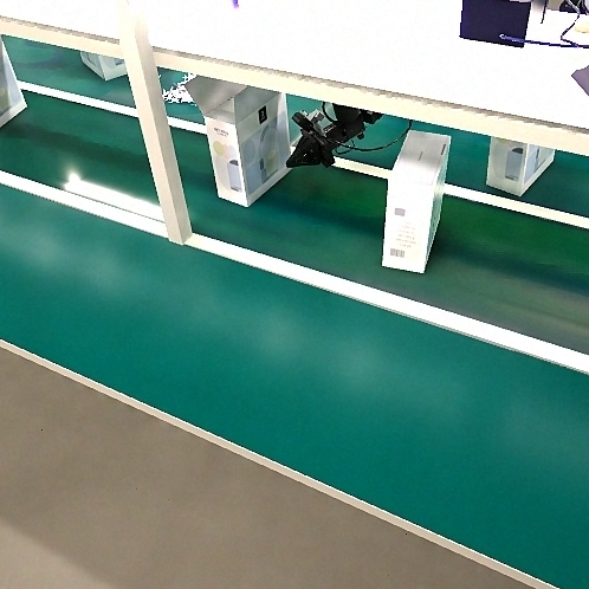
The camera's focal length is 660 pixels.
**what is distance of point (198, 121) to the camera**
1.84m

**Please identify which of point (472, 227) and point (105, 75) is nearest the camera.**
point (472, 227)

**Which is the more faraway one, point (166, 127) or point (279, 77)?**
point (166, 127)

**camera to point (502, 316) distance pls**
1.23m

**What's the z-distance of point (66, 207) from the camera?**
1.57m

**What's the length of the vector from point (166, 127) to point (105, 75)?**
0.93m

